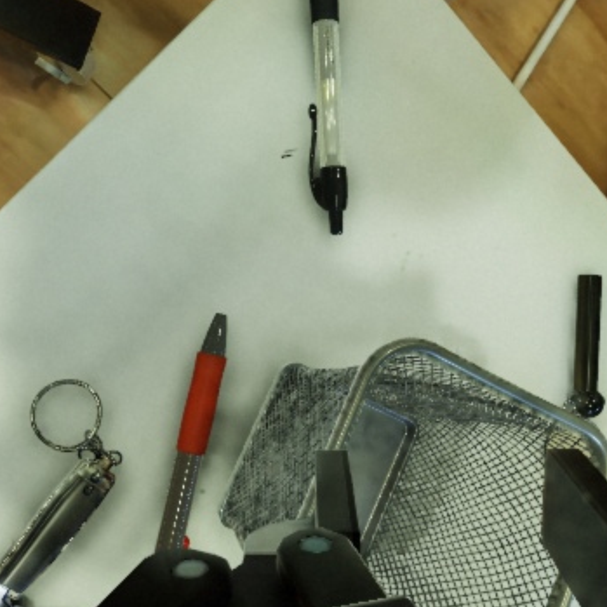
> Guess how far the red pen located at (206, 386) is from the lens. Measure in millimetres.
303mm
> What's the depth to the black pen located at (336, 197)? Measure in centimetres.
32.2cm
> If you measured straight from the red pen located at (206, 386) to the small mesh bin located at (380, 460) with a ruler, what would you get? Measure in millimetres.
88mm
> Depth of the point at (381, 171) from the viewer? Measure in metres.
0.342m
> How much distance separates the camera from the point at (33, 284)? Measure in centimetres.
29.1cm
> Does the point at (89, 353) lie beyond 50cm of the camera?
no
